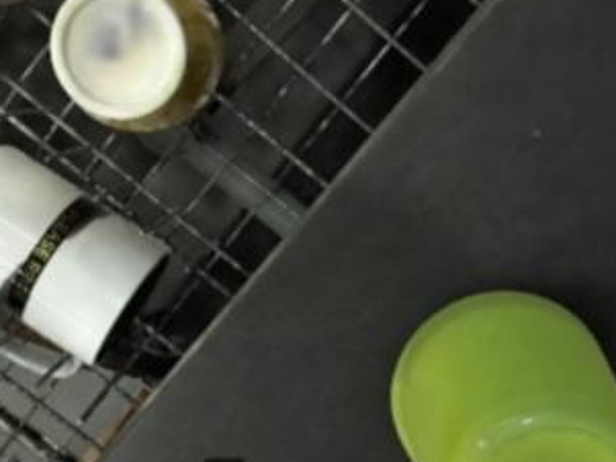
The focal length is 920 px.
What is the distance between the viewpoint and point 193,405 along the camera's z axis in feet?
1.068

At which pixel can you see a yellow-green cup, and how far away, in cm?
(520,399), 23.8 cm

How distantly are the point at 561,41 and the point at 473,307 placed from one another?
9.0 centimetres

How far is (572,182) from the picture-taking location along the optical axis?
0.309 m

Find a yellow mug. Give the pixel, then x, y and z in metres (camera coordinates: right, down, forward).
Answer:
(113, 56), at (-0.091, -0.081, 0.441)

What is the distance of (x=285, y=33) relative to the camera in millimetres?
617

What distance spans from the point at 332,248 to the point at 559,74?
0.304ft

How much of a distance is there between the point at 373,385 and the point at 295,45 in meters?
0.576

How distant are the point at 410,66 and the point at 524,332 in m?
0.657

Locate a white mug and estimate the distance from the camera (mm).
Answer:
(23, 242), 499 mm

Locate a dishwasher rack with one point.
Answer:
(258, 21)

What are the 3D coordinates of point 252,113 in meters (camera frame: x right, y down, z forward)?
(-0.051, -0.108, 0.869)

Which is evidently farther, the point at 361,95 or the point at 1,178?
the point at 361,95

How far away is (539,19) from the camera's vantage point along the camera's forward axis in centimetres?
30.1

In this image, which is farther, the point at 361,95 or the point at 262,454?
the point at 361,95

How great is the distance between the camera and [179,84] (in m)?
0.445

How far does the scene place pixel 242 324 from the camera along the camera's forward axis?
32.0 centimetres

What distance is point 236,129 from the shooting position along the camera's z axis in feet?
2.854

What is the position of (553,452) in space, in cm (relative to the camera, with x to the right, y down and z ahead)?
(6.4, 5.8, 23.6)

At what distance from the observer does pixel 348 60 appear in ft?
2.927

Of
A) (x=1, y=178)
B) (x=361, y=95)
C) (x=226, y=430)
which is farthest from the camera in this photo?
(x=361, y=95)
